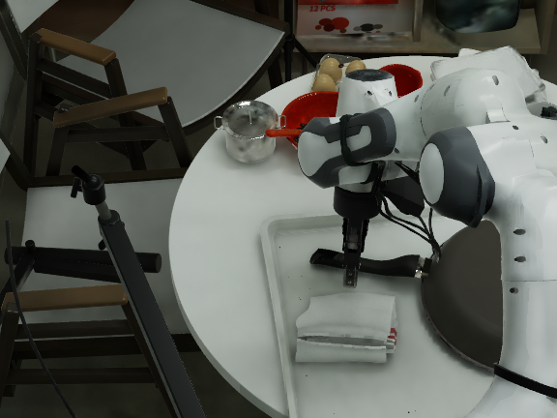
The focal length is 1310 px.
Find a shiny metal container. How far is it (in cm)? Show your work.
Position in the image: (254, 147)
Edge pixels: (226, 145), (273, 151)
Apparent size = sqrt((273 - 226)^2 + (151 - 145)^2) = 47 px
Actual size: about 8.5 cm
Distance from the camera = focal length * actual size / apparent size = 1310 * 8.5 / 47 = 236.9 cm
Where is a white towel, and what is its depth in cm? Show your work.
Position in the image: (338, 335)
Edge pixels: (296, 326), (397, 327)
Apparent size = sqrt((397 - 296)^2 + (327 - 326)^2) = 101 px
Actual size: about 16.1 cm
Distance from the camera = focal length * actual size / apparent size = 1310 * 16.1 / 101 = 208.8 cm
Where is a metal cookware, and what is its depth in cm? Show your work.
Position in the image: (249, 123)
Edge pixels: (221, 119), (278, 119)
Apparent size = 278 - 221 = 57 px
Actual size: about 10.0 cm
Distance from the camera = focal length * actual size / apparent size = 1310 * 10.0 / 57 = 229.8 cm
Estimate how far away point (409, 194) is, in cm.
195.1
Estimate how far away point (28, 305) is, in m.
2.305
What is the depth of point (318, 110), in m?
2.396
